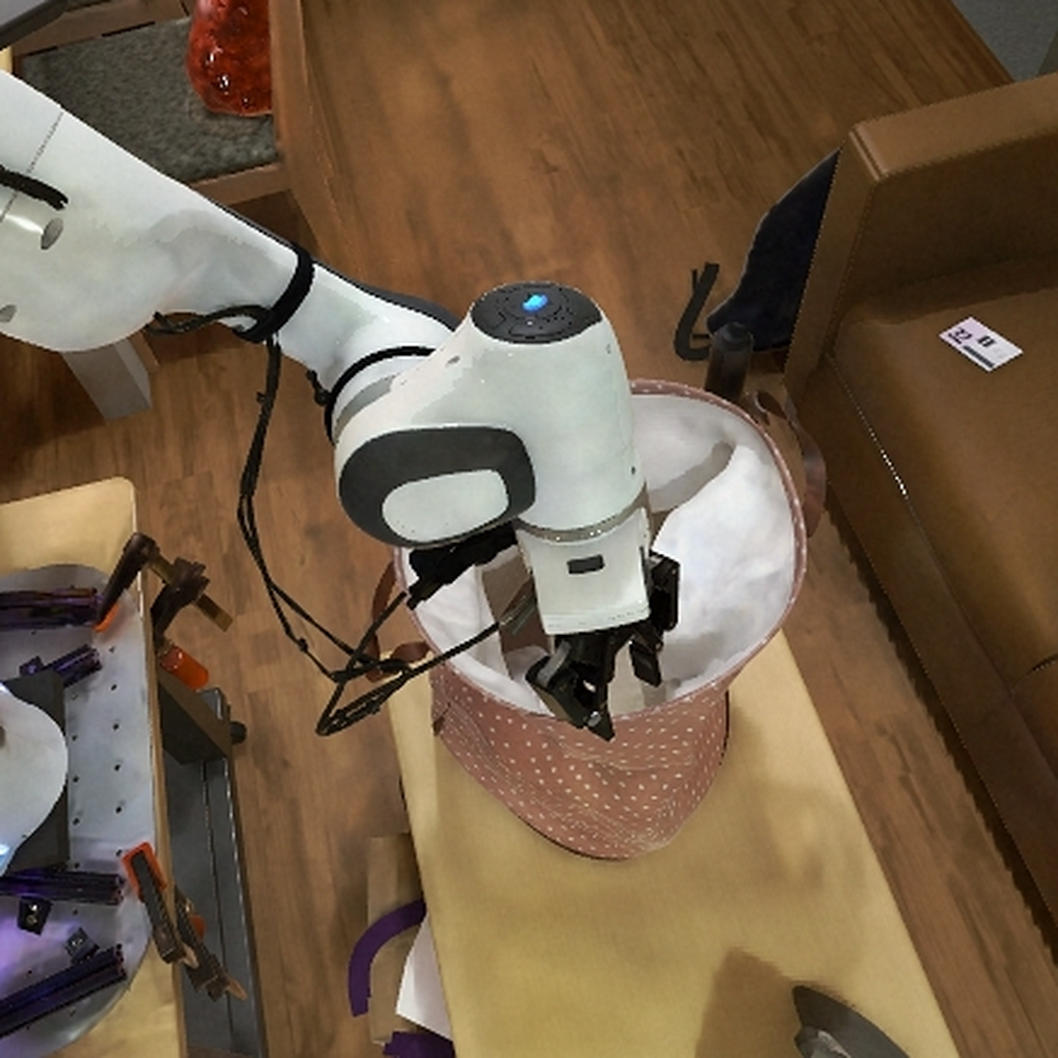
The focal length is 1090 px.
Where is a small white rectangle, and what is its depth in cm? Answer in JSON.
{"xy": [979, 345], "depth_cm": 151.6}
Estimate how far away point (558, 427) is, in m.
0.595
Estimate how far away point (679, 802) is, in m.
1.143
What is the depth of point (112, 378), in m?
2.091
